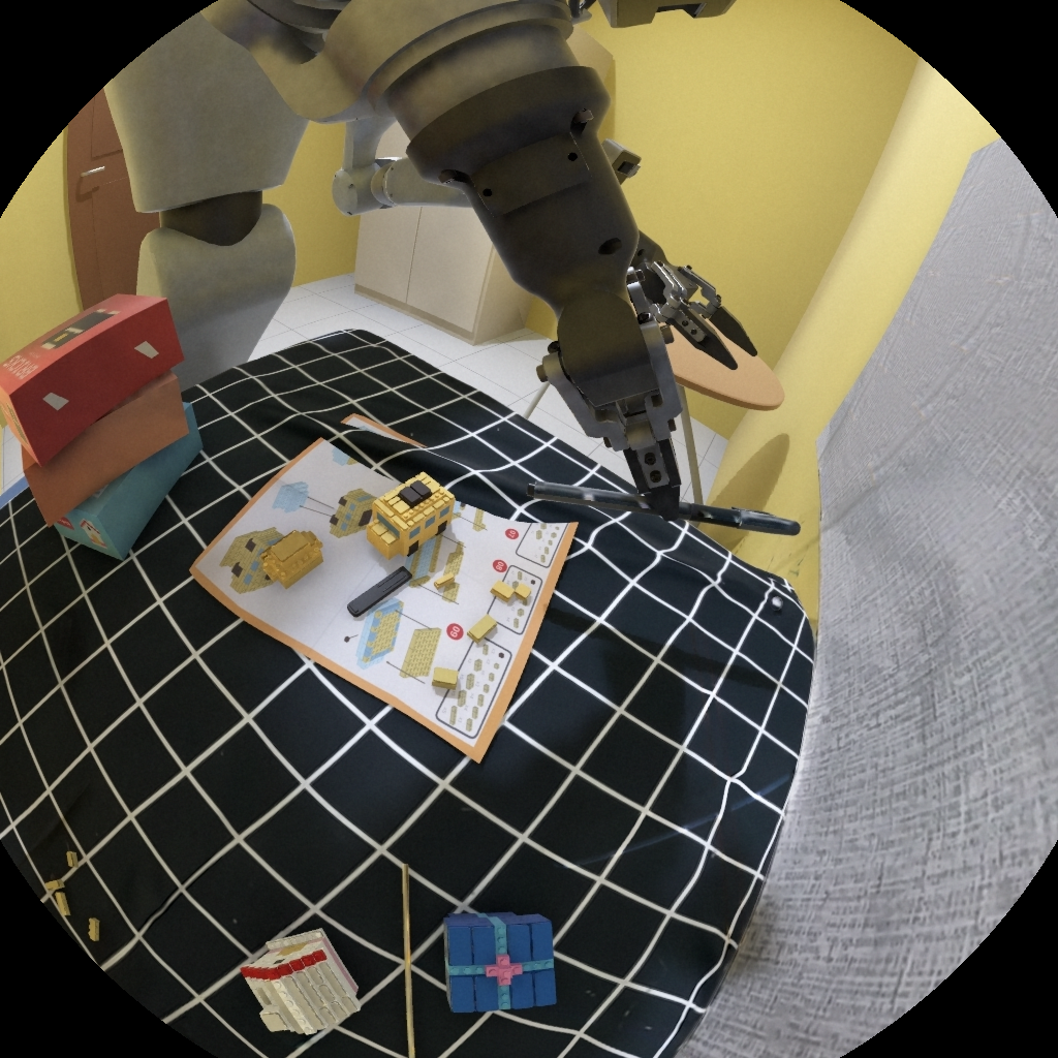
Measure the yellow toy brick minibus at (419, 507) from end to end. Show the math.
True size ≈ 5.3 cm
Edge pixels: (371, 543), (446, 488)
Size in pixels = √((446 − 371)² + (543 − 488)²) = 93 px
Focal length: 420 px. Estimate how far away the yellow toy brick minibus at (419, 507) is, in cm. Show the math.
Depth = focal length × true size / size in pixels = 420 × 5.3 / 93 = 23.9 cm
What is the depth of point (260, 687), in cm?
16.4
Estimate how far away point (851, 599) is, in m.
0.28
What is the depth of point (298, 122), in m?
0.24
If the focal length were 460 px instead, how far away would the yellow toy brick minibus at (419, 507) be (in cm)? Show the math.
Depth = focal length × true size / size in pixels = 460 × 5.3 / 93 = 26.2 cm
